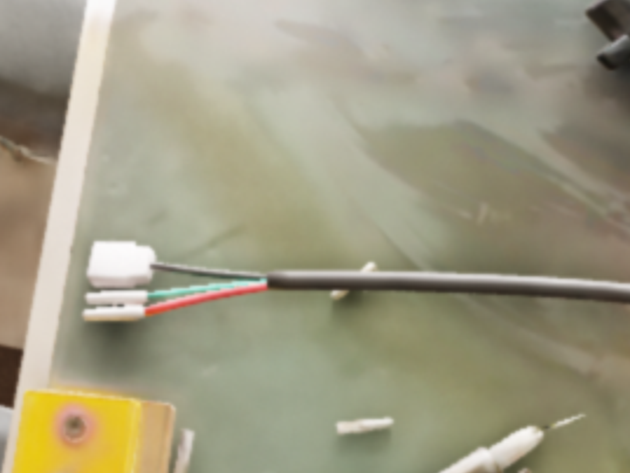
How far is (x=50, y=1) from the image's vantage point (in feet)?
2.197

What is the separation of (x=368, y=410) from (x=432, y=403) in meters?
0.021

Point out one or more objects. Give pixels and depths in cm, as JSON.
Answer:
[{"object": "dark grey cylindrical connector", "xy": [619, 10], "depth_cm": 43.5}]

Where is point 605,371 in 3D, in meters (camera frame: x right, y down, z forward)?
(0.093, 0.043, 0.434)

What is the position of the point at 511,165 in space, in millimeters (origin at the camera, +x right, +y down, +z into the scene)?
(67, -24, 453)

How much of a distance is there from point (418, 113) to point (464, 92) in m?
0.018

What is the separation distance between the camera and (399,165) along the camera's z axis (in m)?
0.456

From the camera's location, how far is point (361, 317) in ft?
1.461

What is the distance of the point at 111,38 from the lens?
1.566 feet

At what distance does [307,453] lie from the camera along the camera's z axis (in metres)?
0.437

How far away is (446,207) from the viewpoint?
0.452 m

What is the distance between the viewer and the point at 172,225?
45.9 cm

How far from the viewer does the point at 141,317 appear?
438 mm
